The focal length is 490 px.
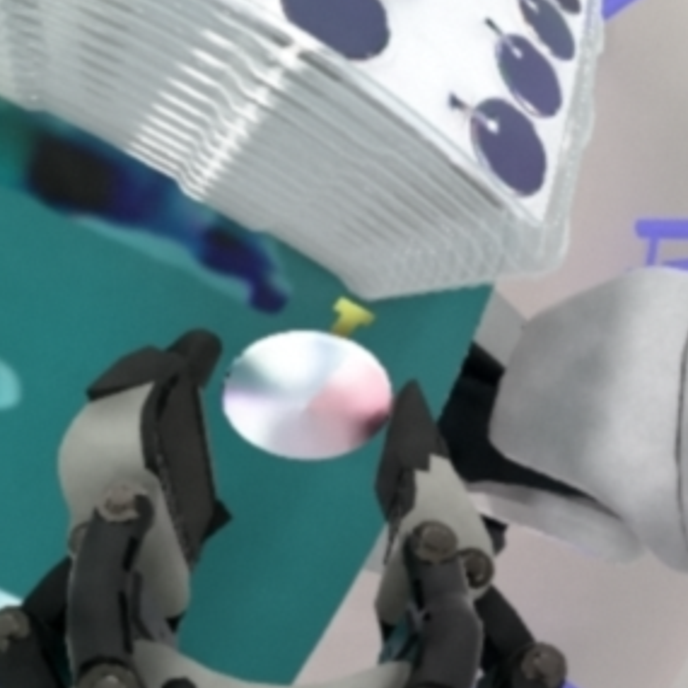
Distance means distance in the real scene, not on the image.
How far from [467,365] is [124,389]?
35.32 inches

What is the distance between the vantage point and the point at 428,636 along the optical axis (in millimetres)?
62

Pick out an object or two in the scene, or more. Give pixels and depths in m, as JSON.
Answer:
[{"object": "shiny round disc", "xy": [300, 414], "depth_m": 0.131}, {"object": "dark round disc", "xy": [327, 18], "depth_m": 0.150}]

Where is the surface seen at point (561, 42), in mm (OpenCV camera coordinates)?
(124, -164, 216)

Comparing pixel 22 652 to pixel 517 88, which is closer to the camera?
pixel 22 652

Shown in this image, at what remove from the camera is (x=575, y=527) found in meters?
0.34

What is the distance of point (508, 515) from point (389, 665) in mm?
412

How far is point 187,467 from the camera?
0.331ft

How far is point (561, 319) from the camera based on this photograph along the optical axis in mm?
374

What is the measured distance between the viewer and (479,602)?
83mm

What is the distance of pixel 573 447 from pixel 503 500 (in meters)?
0.15

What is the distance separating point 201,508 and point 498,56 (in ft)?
0.71

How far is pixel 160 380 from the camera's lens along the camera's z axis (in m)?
0.09

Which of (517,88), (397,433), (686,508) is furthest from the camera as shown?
(686,508)

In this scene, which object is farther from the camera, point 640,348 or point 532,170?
point 640,348

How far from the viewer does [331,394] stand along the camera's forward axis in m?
0.13

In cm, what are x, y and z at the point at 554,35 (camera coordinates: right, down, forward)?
(11.9, -16.6, 21.3)

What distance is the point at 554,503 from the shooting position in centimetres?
35.8
